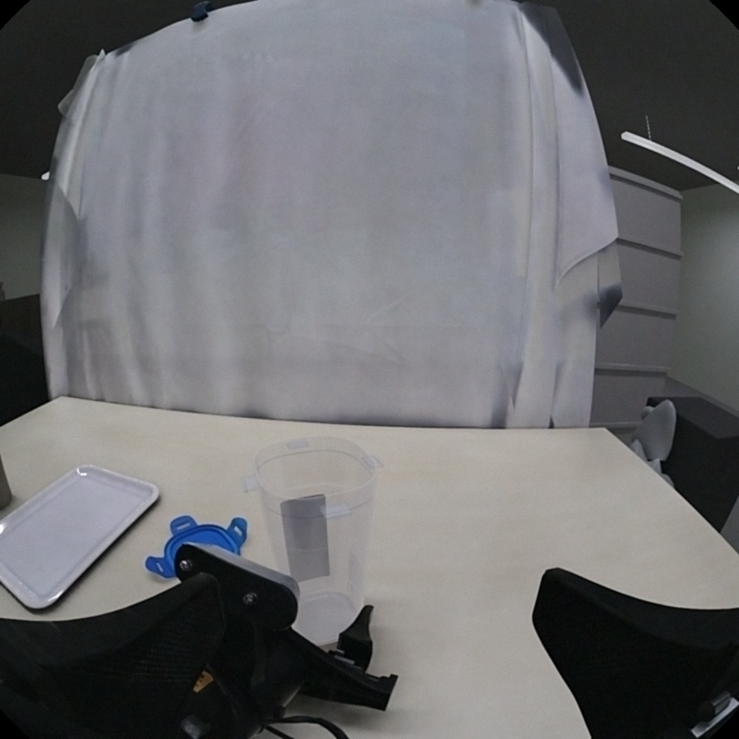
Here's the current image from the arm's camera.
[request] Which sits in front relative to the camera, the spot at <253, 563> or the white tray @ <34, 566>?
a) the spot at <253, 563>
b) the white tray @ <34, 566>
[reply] a)
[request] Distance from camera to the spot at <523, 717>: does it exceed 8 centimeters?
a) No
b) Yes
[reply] b)
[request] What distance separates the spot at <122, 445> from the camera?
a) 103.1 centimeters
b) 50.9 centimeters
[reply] b)
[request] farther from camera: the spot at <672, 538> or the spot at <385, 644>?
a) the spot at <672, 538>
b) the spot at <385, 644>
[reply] a)
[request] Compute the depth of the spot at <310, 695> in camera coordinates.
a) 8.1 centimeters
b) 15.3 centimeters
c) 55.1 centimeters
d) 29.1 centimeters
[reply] b)
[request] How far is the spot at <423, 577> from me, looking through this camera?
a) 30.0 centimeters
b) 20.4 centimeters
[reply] a)
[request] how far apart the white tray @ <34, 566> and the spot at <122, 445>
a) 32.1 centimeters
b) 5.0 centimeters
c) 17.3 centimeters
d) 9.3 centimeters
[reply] a)
